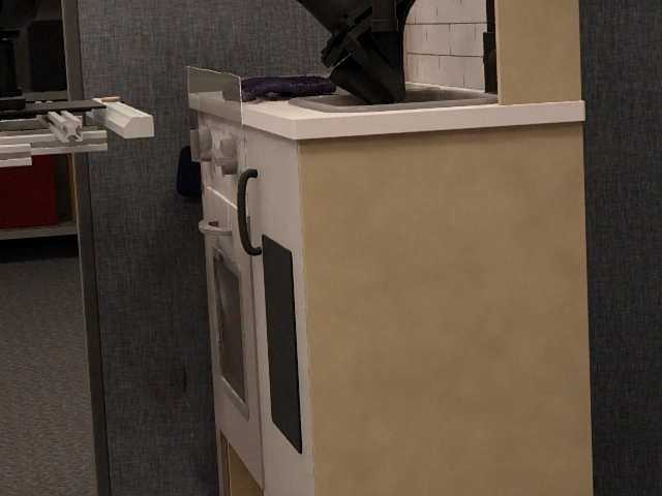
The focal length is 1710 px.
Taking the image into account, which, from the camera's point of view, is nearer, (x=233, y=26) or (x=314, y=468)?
(x=314, y=468)

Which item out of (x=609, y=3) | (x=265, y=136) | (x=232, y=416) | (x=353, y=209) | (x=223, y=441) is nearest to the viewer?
(x=353, y=209)

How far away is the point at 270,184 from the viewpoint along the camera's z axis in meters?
1.713

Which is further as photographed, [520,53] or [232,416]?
[232,416]

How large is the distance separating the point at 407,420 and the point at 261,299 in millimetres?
276

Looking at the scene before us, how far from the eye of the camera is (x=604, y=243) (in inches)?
95.14

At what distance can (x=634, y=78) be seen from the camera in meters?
2.396

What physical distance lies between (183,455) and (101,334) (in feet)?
0.662

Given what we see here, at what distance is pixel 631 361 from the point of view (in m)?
2.448

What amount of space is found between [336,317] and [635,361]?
3.187 feet

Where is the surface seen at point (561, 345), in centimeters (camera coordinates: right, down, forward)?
(22.0, 9.4, 163.7)

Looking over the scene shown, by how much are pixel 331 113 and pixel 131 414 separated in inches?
32.27

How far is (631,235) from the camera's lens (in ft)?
7.953

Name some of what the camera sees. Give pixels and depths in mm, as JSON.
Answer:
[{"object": "purple folded towel", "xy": [277, 84], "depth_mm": 1855}, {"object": "toy oven door", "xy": [218, 225], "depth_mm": 2050}, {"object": "oven knob", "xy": [227, 146], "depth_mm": 1897}]

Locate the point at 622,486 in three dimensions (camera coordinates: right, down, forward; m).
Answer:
(0.421, 0.344, 2.469)

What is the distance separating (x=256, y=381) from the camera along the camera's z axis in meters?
1.873

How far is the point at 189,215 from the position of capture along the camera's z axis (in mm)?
2281

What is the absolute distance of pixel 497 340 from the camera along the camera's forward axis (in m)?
1.622
